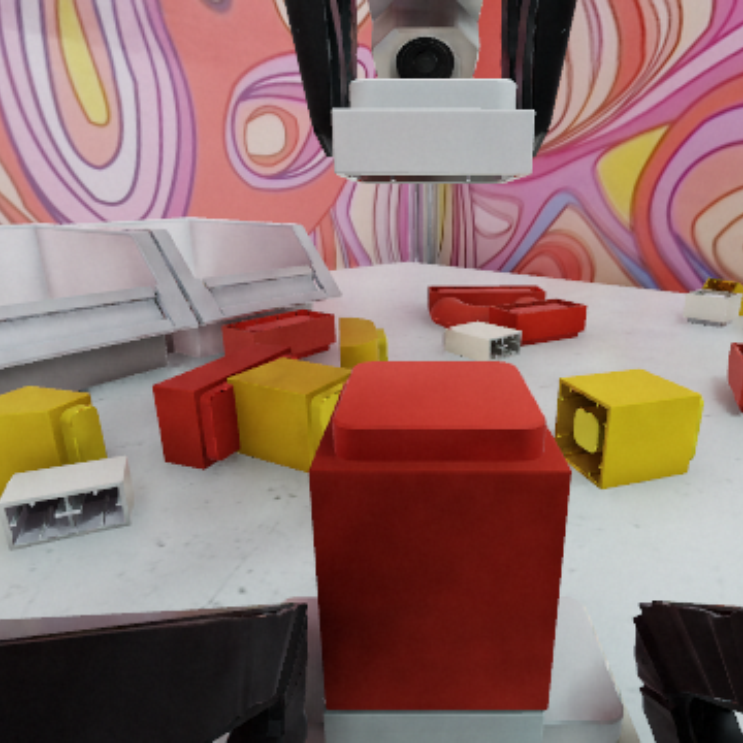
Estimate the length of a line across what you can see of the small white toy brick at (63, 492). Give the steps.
Physical size ≈ 2.3 cm
Opposite edges: (59, 466), (72, 536)
Apparent size = sqrt((72 - 59)^2 + (536 - 466)^2) = 71 px
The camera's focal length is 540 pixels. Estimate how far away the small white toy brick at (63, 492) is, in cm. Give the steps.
Depth = focal length * physical size / apparent size = 540 * 2.3 / 71 = 17.5 cm
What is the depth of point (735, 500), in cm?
18.2
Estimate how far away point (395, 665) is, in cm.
7.3
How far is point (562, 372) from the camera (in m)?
0.31
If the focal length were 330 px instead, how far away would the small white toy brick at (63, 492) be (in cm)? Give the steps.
Depth = focal length * physical size / apparent size = 330 * 2.3 / 71 = 10.7 cm
